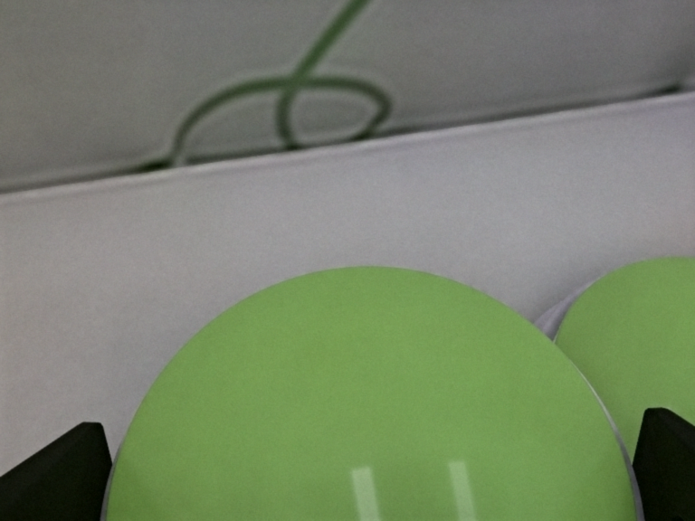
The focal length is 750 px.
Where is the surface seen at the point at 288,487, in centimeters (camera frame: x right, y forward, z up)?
(-0.7, 9.2, -2.8)

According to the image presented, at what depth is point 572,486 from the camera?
0.095m

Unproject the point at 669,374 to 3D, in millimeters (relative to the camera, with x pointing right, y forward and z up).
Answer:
(68, 160, -24)

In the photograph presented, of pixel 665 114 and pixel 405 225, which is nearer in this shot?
pixel 405 225

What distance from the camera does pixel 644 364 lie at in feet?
0.534

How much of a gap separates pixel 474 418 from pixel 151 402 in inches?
1.77

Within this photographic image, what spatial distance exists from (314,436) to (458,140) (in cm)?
18.0

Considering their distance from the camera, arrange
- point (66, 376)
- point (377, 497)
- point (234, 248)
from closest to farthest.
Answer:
1. point (377, 497)
2. point (66, 376)
3. point (234, 248)

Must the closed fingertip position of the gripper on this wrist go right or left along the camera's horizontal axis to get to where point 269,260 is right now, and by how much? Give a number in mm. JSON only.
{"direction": "left", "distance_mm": 27}

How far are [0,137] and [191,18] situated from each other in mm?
75

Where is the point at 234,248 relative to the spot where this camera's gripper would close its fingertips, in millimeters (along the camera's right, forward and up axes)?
(-38, 123, 32)

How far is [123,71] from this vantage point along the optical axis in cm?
22.4

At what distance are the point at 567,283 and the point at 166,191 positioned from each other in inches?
5.16

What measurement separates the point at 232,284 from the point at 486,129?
10.3 centimetres

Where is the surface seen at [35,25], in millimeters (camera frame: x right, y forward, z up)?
(-85, 206, 64)

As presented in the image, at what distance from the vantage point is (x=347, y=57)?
0.233 metres

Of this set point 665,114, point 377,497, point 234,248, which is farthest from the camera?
point 665,114

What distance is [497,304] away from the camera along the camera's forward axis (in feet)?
0.366

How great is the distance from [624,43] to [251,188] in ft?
0.432

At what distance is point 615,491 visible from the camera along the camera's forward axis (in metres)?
0.098

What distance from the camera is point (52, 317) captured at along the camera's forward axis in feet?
0.733

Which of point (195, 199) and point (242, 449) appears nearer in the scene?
point (242, 449)

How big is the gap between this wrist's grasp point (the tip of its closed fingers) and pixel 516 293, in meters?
0.121

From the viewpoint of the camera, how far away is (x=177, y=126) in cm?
24.5

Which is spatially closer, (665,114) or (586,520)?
(586,520)

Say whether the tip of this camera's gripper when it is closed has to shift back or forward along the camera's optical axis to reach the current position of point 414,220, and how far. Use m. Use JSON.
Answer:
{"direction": "forward", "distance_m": 0.127}

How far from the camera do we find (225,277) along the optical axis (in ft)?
0.753
